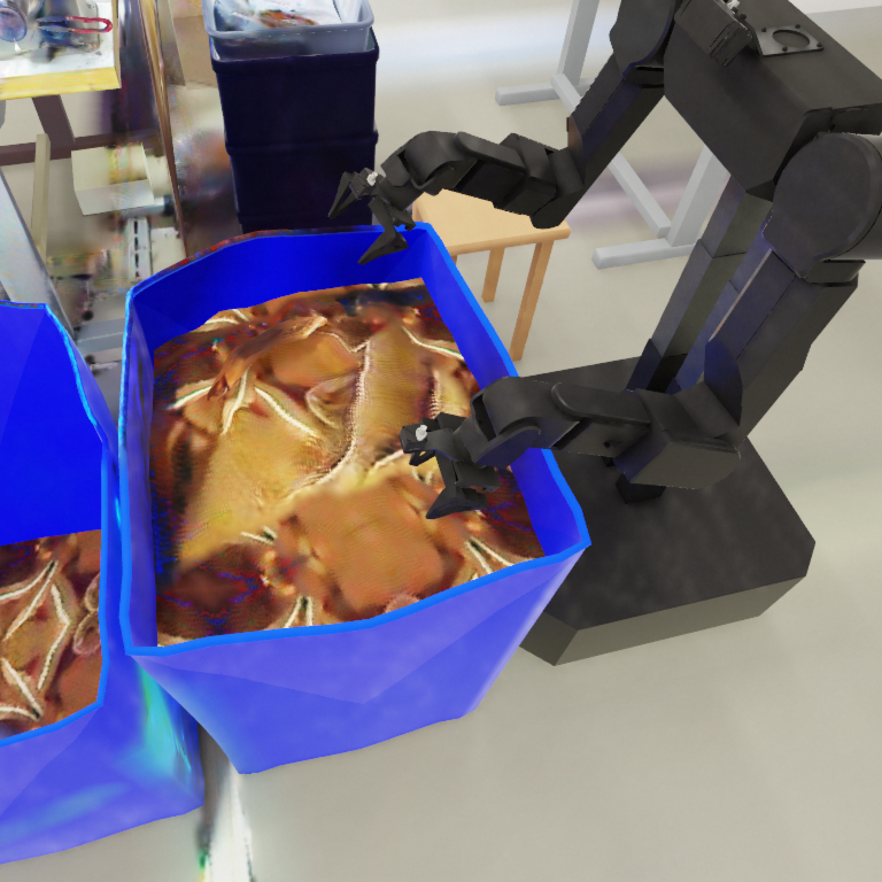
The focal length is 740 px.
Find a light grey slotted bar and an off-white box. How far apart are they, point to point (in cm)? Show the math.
Light grey slotted bar: pixel (137, 225), depth: about 234.7 cm
Off-white box: pixel (122, 171), depth: about 239.4 cm
Offset in the image plane: about 20.0 cm
Depth offset = 239.4 - 234.7 = 4.7 cm
Straight-line distance = sqrt(offset in the image plane^2 + depth offset^2) = sqrt(20.0^2 + 4.7^2) = 20.5 cm
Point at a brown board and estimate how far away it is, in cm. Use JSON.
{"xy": [156, 78], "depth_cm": 177.1}
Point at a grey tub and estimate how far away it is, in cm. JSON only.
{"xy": [268, 41], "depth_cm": 171.3}
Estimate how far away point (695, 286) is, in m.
1.167
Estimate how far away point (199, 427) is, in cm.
111.5
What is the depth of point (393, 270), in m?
1.298
